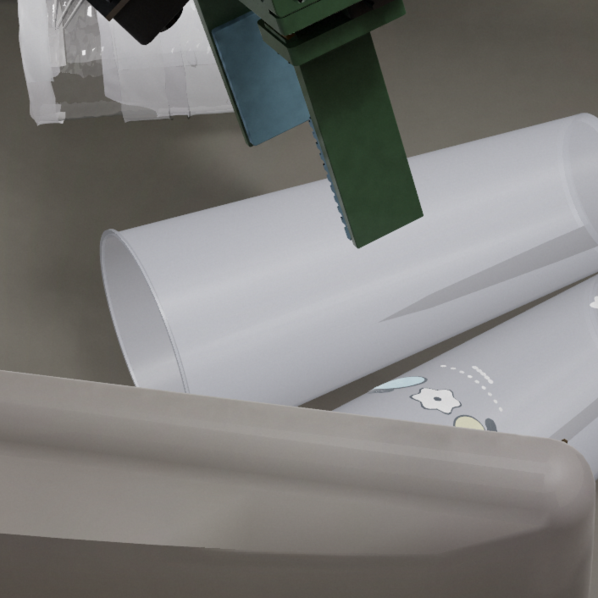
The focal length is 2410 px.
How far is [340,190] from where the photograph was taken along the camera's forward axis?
2.435 feet

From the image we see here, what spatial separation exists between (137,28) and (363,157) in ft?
0.260

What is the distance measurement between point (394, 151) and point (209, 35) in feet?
0.315

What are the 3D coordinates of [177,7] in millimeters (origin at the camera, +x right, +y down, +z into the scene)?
(-37, -89, 735)

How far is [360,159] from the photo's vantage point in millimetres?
740

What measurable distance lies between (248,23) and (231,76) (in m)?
0.019

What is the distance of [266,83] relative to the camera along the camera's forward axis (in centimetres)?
81.8

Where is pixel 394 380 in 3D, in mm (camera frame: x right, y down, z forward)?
(30, 26, 760)

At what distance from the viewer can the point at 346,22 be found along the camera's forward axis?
69.4 cm

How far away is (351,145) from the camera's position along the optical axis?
736 mm

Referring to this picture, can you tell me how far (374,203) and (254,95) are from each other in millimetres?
88

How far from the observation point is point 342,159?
0.737m

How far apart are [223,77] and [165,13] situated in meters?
0.085

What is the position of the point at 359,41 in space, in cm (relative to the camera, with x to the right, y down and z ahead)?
(1.8, -7.7, 72.0)

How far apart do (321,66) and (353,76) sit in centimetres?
1.2

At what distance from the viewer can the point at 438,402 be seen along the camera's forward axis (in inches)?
29.21

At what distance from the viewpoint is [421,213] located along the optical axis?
75.9 cm

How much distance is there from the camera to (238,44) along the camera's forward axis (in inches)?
31.79

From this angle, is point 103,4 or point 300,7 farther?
point 103,4
